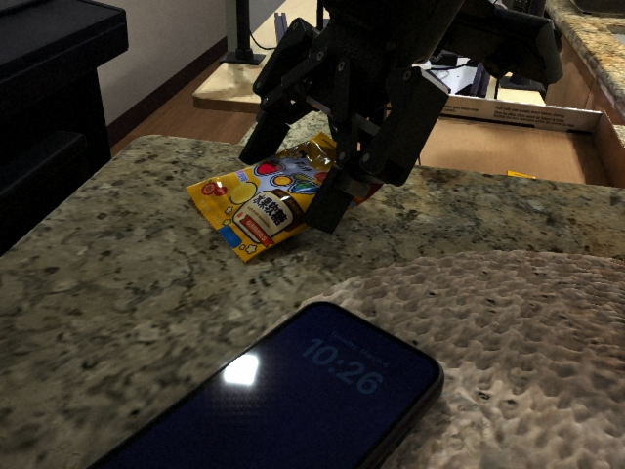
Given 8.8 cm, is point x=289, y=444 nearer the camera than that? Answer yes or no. no
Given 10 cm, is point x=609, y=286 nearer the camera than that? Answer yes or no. no
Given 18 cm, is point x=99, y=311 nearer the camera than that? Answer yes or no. no
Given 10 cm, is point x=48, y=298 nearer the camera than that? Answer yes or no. no
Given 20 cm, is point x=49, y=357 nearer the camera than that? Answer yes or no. no
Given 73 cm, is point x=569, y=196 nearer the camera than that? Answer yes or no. yes
